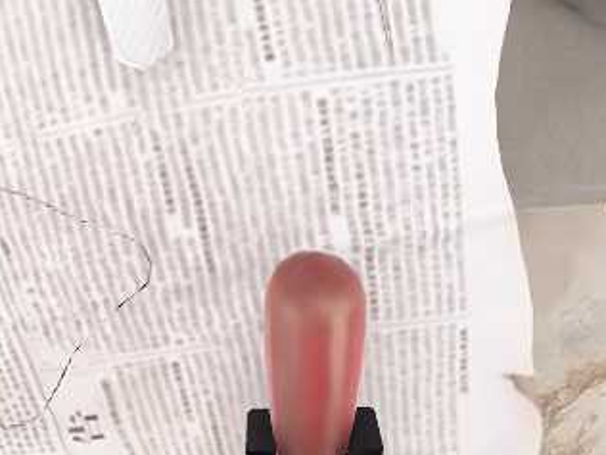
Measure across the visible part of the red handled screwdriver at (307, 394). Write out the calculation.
Real span ≈ 2.3 cm
Opposite edges: (268, 394), (358, 394)
Apparent span = 358 - 268 = 90 px
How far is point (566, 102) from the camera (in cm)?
40.8
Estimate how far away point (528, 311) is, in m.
0.165
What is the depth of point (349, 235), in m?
0.157
